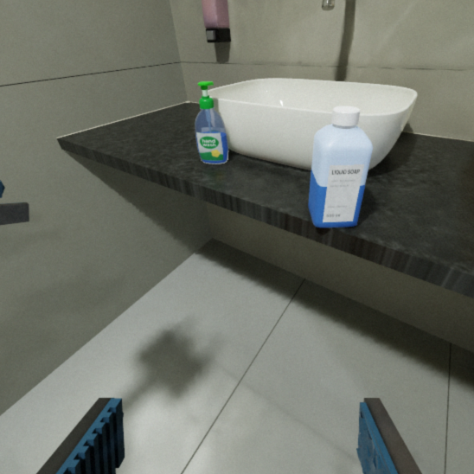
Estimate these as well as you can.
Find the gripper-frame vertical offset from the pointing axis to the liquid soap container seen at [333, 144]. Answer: 14.1 cm up.
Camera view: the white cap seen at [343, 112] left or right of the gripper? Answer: right
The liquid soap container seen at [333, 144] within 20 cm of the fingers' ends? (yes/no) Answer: no
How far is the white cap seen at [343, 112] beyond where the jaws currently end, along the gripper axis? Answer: 23.0 cm forward.
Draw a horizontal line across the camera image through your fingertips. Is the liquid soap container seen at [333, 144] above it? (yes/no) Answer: Yes.
